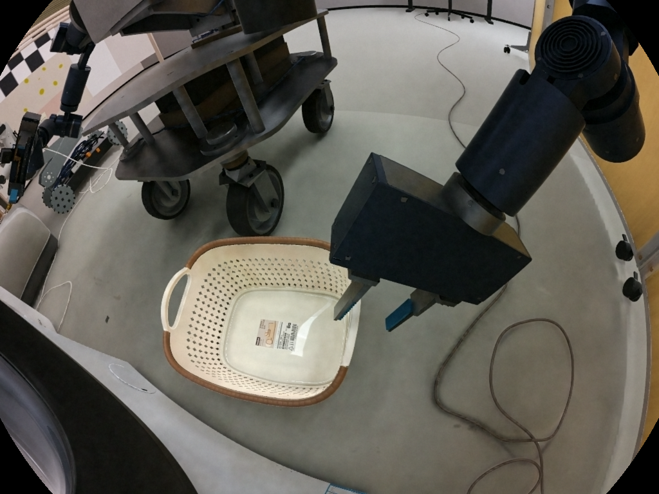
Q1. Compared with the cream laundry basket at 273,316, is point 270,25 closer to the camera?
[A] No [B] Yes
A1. [B]

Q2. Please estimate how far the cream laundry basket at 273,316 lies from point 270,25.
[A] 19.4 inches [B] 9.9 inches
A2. [A]

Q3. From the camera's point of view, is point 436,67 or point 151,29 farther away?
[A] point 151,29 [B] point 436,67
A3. [B]

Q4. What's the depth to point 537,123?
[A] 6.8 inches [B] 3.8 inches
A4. [B]

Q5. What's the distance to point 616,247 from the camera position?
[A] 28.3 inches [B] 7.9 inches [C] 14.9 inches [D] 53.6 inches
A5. [C]

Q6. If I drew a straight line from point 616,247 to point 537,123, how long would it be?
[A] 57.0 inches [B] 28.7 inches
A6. [B]

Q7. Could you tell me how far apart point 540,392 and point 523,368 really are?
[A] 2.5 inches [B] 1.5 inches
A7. [A]

